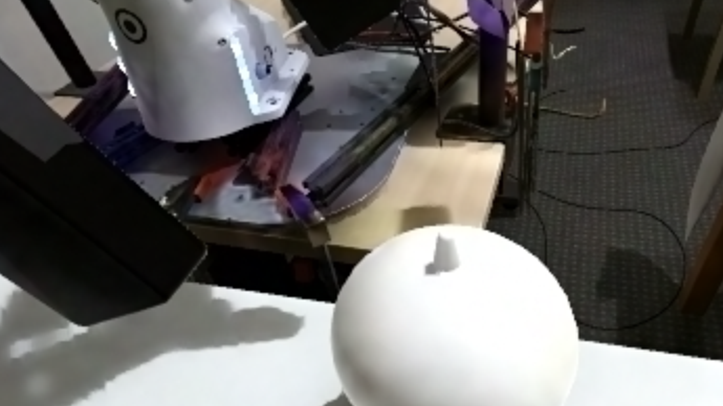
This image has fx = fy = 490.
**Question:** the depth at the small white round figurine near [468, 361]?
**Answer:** 7.0 centimetres

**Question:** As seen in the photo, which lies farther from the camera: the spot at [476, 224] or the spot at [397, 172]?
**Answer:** the spot at [397, 172]

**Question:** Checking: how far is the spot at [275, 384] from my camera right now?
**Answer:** 13.9 centimetres

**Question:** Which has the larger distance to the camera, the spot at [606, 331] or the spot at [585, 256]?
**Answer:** the spot at [585, 256]

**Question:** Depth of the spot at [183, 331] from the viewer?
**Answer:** 16.2 centimetres

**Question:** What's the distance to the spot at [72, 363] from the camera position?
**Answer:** 16.0 centimetres

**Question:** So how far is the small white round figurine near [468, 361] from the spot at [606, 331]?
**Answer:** 129.1 centimetres

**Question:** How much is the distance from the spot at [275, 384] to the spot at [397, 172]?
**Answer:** 44.3 centimetres

